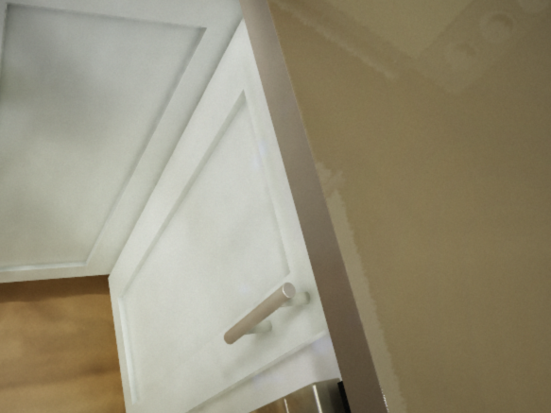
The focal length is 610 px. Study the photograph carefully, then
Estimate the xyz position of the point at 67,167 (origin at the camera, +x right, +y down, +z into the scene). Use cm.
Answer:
(-26.2, -4.9, 76.3)

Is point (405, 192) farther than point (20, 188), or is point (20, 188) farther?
point (20, 188)

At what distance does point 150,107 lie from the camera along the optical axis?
2.242 ft

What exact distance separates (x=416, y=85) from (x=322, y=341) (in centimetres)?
22.4

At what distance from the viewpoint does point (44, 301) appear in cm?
119.4

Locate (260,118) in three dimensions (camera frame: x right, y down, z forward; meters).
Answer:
(-0.013, -0.078, 0.535)

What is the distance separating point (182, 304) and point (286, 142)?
392mm

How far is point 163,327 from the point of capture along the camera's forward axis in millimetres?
863

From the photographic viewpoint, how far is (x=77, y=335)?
3.913ft

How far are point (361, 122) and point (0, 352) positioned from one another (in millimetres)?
937

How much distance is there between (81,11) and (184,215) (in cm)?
30.5

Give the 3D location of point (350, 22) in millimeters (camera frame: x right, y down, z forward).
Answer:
(62, -154, 506)

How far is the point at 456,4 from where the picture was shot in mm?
591

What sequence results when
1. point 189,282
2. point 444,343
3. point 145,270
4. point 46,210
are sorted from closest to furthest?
point 444,343 < point 189,282 < point 46,210 < point 145,270

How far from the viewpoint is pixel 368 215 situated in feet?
1.373

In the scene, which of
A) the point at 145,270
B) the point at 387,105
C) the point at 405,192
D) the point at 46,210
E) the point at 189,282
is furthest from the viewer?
the point at 145,270

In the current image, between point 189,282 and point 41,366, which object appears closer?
point 189,282

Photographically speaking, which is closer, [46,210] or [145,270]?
[46,210]

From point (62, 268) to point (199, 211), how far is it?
1.528ft

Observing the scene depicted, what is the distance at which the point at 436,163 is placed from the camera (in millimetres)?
473

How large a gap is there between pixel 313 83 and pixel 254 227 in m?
0.173

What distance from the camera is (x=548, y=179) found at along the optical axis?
0.527m

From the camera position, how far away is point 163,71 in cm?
62.9
